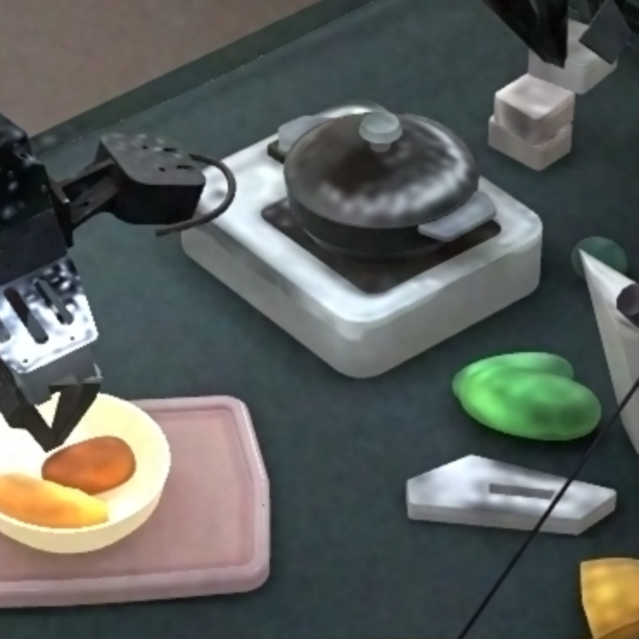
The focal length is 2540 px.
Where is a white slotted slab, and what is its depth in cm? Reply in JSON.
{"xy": [531, 493], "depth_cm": 140.7}
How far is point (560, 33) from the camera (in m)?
1.493
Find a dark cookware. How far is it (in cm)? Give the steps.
Location: (347, 177)
Opposite edges: (286, 169), (476, 169)
Size in the image = 476 - 286 = 190 px
True size: about 11.3 cm
Distance = focal length * true size / size in the image = 2540 * 11.3 / 190 = 151.1 cm
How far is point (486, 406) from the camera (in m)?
1.443
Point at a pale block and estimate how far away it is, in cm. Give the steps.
Location: (548, 114)
Opposite edges: (495, 94), (566, 124)
Size in the image = sqrt((566 - 495)^2 + (124 - 94)^2) = 77 px
True size: about 5.0 cm
Distance = focal length * true size / size in the image = 2540 * 5.0 / 77 = 164.9 cm
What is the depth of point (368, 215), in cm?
148.6
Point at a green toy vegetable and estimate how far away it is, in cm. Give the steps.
Location: (527, 408)
Opposite edges: (455, 396), (595, 396)
Size in the image = 595 - 455 = 140 px
True size: about 7.9 cm
Distance = focal length * true size / size in the image = 2540 * 7.9 / 140 = 143.3 cm
